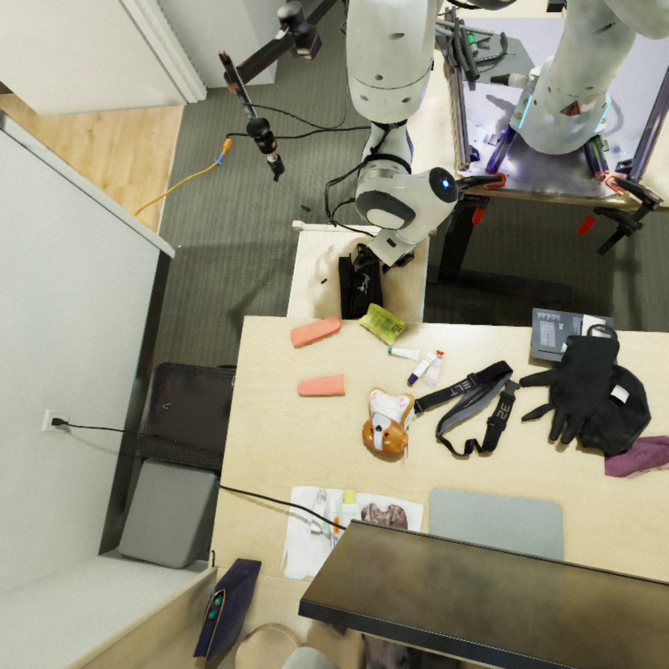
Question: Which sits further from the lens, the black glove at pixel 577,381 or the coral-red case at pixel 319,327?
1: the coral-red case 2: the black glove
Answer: 1

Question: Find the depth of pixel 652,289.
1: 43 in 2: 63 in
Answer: 2

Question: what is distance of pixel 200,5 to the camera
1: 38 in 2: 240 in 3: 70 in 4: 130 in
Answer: 3

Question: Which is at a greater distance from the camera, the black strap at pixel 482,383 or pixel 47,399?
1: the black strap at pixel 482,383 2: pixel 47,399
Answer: 2

